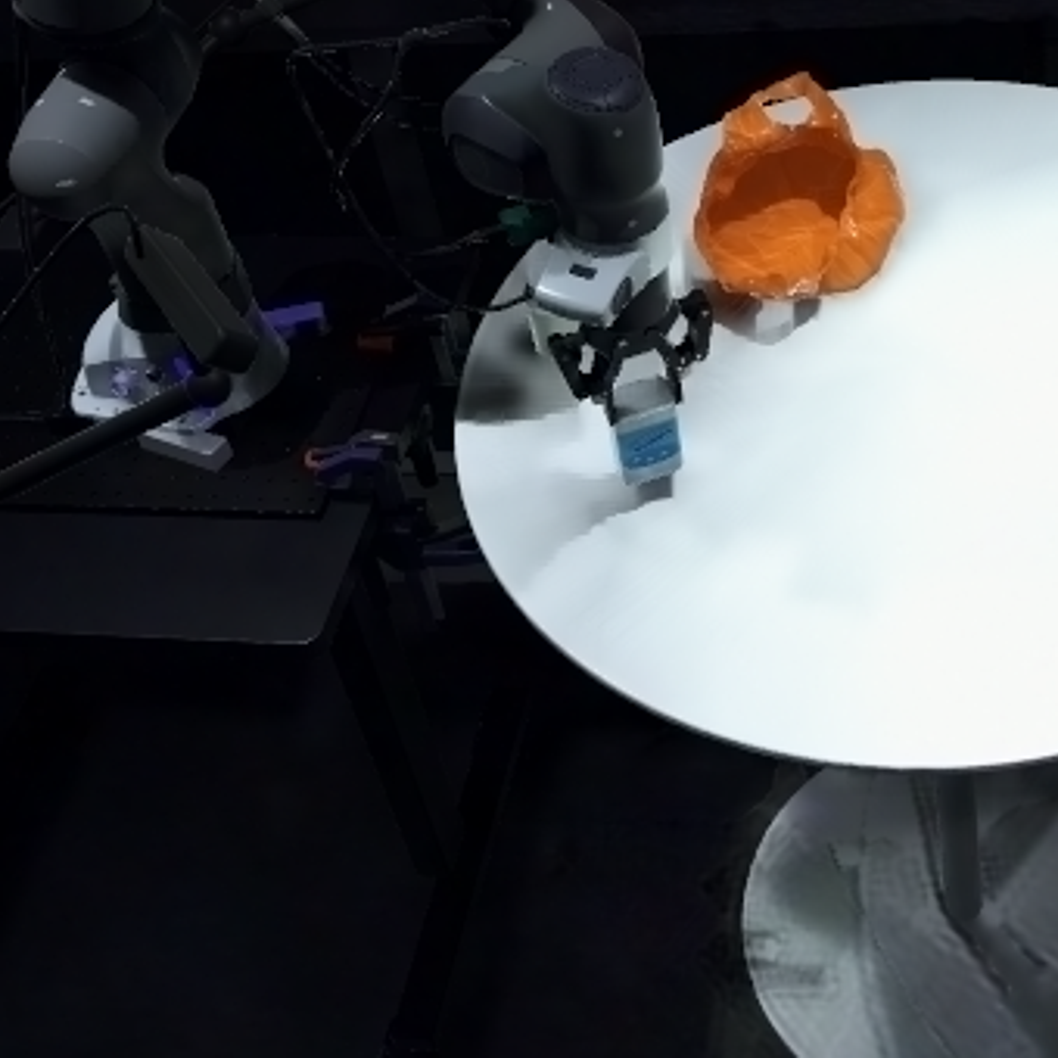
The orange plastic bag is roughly 21cm across.
